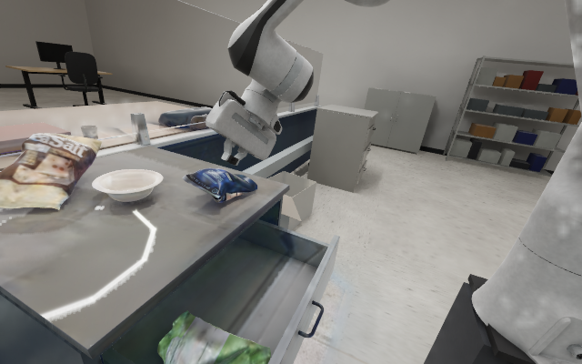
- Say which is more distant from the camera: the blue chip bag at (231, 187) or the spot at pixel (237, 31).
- The blue chip bag at (231, 187).
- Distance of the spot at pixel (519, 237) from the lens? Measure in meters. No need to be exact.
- Approximately 0.39 m.
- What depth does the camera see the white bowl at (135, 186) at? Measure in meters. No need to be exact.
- Approximately 0.70 m.
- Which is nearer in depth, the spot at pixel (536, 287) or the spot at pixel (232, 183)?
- The spot at pixel (536, 287).
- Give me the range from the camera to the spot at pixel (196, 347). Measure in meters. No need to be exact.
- Approximately 0.48 m.
